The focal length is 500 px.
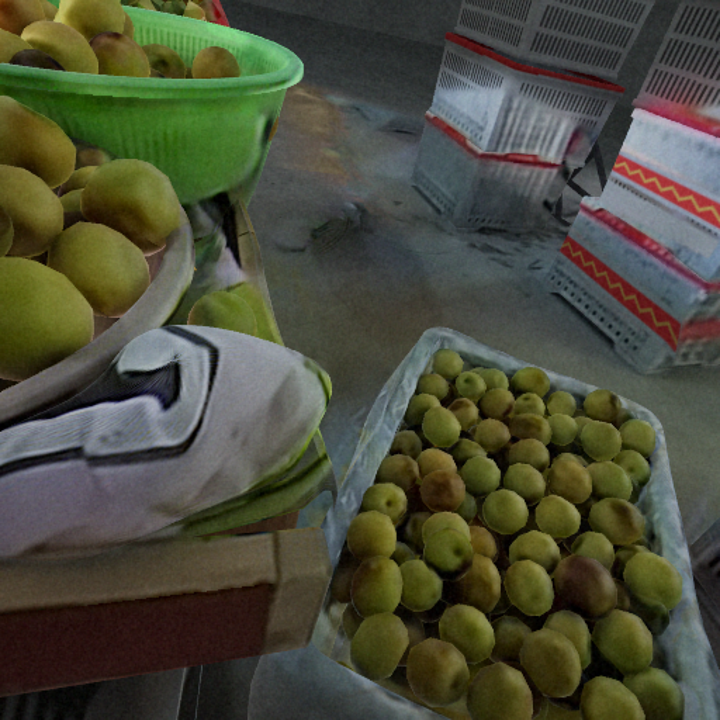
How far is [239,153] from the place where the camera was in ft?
1.124

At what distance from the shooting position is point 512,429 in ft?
1.718

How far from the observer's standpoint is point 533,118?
1399 millimetres

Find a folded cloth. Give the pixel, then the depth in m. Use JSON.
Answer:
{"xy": [190, 456], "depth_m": 0.125}

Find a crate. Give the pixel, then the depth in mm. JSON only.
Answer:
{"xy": [598, 248], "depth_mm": 1206}

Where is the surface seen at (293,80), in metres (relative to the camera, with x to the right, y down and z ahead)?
(-0.045, -0.186, 0.337)

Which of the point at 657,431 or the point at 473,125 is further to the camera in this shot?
the point at 473,125

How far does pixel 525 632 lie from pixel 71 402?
0.340 metres

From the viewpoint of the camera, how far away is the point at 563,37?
4.254 ft

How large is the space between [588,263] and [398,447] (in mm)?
969

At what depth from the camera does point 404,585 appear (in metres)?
0.356

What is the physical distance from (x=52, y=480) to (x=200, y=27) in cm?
46.0

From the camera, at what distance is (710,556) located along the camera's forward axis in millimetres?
678

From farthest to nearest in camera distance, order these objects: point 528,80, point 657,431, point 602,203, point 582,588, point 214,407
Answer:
point 528,80
point 602,203
point 657,431
point 582,588
point 214,407

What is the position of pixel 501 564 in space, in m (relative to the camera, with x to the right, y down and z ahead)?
(0.128, 0.185, 0.456)

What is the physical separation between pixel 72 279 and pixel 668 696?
42.3cm

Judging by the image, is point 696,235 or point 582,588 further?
point 696,235

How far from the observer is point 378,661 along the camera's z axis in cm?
30.4

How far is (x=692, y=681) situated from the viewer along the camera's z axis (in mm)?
357
